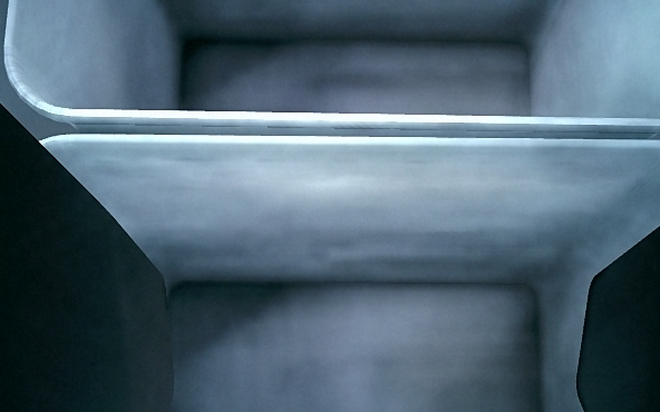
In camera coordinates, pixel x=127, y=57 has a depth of 0.16 metres.
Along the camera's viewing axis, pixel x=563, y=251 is 0.16 metres out.
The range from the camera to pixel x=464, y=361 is 0.19 metres.
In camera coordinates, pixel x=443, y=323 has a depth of 0.19 metres.
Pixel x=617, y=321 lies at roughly 0.06 metres from the camera.
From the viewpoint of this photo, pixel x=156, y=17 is 0.18 metres away.
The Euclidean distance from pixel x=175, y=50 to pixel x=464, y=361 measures 0.10 metres.
